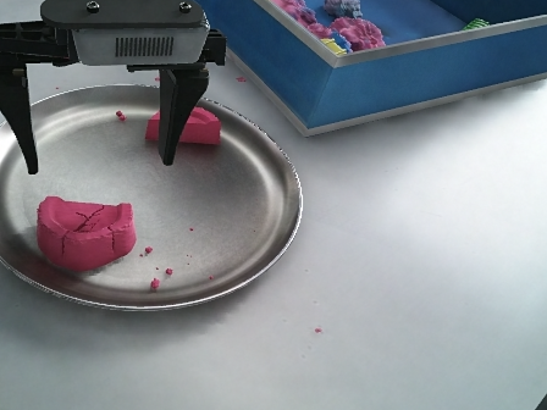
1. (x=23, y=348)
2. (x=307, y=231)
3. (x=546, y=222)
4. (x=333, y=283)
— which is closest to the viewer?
(x=23, y=348)

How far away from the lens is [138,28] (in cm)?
27.4

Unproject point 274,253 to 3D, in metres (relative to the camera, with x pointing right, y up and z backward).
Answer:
(0.000, -0.036, -0.431)

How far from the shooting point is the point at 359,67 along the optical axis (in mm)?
528

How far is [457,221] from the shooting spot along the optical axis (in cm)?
51.8

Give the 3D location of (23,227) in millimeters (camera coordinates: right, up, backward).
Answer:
(-185, -17, -414)

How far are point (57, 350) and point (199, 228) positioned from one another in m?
0.143

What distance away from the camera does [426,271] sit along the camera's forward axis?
46.6cm

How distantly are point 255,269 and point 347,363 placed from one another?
0.092 m

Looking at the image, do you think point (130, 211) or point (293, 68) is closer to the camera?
point (130, 211)

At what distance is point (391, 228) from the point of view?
1.622 ft

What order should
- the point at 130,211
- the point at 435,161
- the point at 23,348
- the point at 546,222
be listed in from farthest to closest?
the point at 435,161 > the point at 546,222 > the point at 130,211 > the point at 23,348

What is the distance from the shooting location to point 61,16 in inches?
10.29

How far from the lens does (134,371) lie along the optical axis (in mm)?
354

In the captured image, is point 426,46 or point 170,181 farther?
point 426,46

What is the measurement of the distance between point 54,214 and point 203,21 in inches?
7.50

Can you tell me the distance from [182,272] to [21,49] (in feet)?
0.603

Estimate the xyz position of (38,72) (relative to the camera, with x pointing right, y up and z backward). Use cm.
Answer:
(-23.4, 13.2, -55.8)

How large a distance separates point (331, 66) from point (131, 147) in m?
0.191

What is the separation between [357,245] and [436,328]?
9.0 centimetres

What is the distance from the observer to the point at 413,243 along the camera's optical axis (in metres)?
0.487

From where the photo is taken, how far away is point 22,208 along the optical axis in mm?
427

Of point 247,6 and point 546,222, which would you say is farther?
point 247,6
